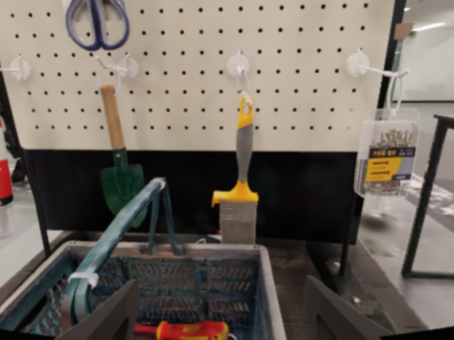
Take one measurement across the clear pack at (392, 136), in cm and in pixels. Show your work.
Physical span ≈ 6.8 cm
Edge pixels: (361, 132), (417, 140)
Apparent span = √((417 − 361)² + (140 − 132)²) = 57 px
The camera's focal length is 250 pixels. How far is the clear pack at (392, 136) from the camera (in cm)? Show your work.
Distance from the camera = focal length × physical span ÷ apparent span = 250 × 6.8 ÷ 57 = 29.8 cm
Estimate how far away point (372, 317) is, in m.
0.402
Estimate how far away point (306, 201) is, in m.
0.548
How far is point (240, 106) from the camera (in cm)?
30.9
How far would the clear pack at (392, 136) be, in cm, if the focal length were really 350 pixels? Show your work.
Distance from the camera = focal length × physical span ÷ apparent span = 350 × 6.8 ÷ 57 = 41.8 cm
